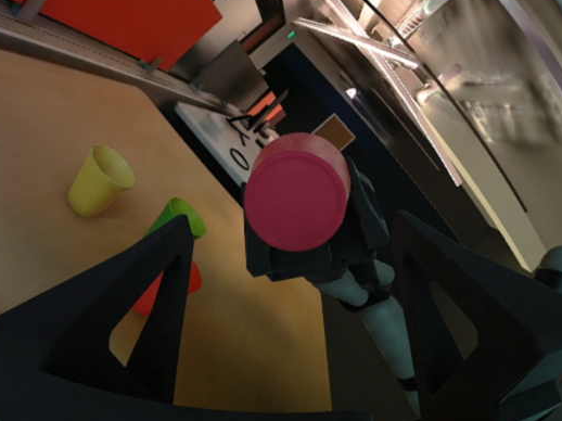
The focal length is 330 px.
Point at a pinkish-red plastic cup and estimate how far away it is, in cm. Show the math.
Position in the image: (316, 181)
Edges: (248, 180), (345, 203)
Size in the image = sqrt((345 - 248)**2 + (203 - 180)**2) = 100 px
Real size ~ 5.1 cm
Depth = focal length * real size / size in the image = 330 * 5.1 / 100 = 16.8 cm
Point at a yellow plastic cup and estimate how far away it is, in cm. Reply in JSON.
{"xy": [107, 165], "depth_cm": 42.0}
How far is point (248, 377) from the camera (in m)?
0.418
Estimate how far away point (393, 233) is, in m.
0.115
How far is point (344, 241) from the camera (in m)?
0.297
